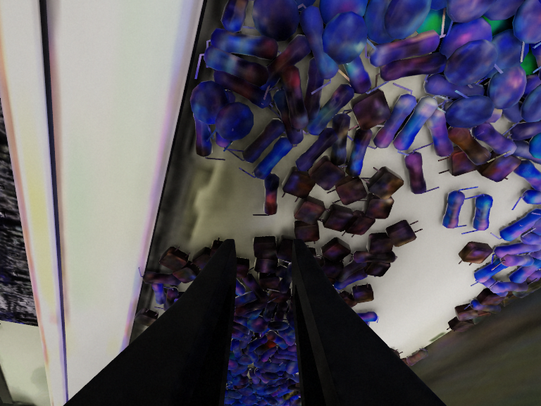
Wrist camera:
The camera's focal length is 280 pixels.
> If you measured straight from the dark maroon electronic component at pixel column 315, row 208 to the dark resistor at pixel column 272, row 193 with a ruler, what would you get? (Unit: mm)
18
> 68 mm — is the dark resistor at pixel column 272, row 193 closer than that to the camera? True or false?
False.
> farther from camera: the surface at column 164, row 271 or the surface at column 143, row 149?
surface at column 164, row 271
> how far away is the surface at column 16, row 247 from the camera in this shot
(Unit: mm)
136
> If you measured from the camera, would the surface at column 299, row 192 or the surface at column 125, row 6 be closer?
surface at column 125, row 6
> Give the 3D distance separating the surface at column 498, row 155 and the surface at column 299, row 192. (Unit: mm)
68
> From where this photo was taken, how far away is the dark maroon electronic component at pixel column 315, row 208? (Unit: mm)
108
